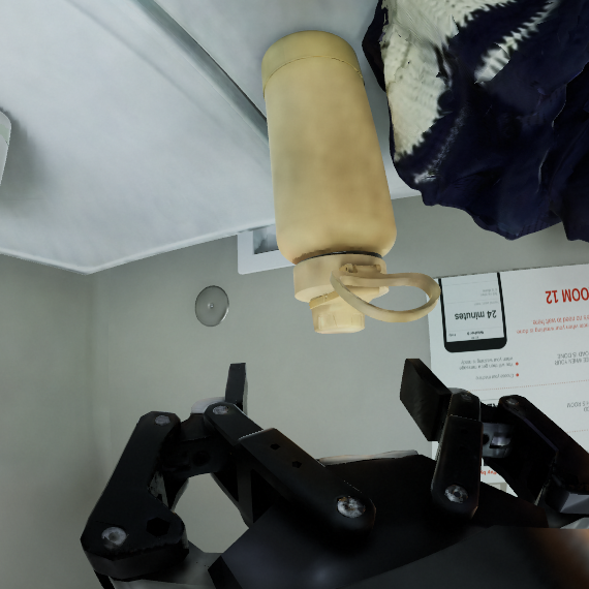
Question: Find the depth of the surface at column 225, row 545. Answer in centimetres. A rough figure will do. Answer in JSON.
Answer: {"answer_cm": 79}

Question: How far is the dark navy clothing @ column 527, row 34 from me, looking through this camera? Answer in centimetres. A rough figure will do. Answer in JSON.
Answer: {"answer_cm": 16}

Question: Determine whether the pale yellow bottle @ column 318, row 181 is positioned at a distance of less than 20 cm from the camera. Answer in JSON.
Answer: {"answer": false}

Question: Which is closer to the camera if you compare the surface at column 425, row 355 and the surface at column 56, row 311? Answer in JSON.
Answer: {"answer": "surface at column 425, row 355"}

